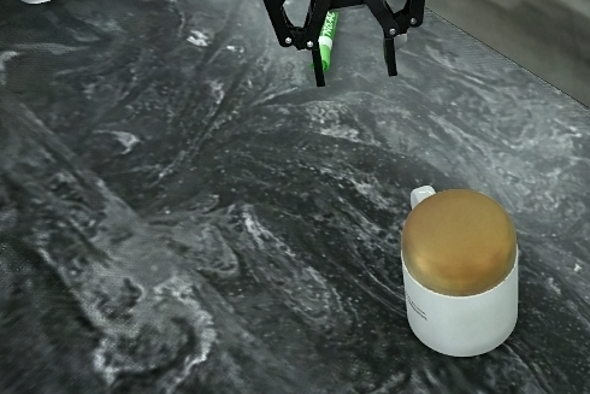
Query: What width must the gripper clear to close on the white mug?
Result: Width-wise, the white mug comes in at 8.3 centimeters.
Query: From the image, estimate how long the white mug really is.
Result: Taking its longest dimension, the white mug measures about 13.5 centimeters.
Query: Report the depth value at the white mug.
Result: The range from the camera to the white mug is 84.2 centimeters.
